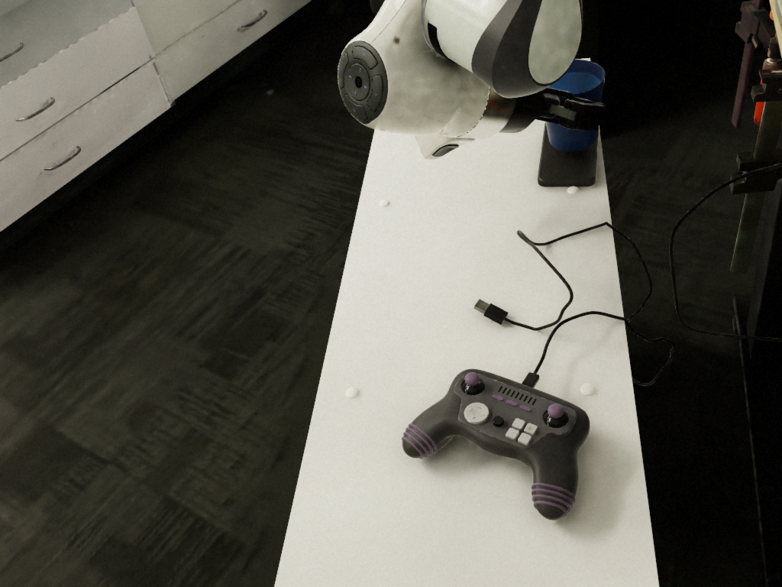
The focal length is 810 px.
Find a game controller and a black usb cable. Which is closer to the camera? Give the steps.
Game controller: pixel (556, 426), depth ≈ 65.9 cm
Black usb cable: pixel (485, 308), depth ≈ 80.9 cm
Depths: 65.9 < 80.9
Closer to the camera: game controller
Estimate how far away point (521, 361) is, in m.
0.770
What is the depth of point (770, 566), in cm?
113.1
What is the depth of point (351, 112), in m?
0.728
